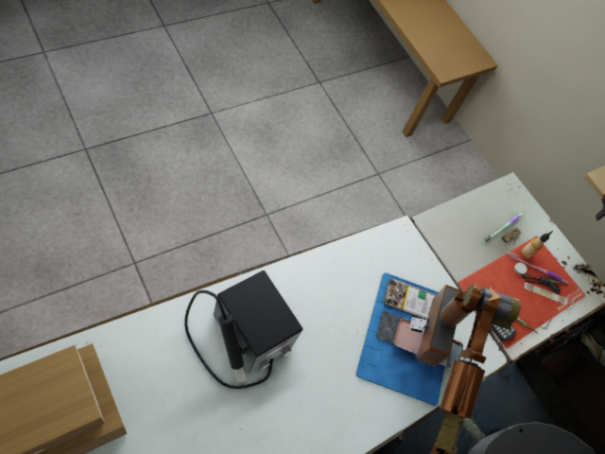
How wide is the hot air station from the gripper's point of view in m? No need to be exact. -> 0.2 meters.
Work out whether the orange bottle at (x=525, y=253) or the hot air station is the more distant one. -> The orange bottle.
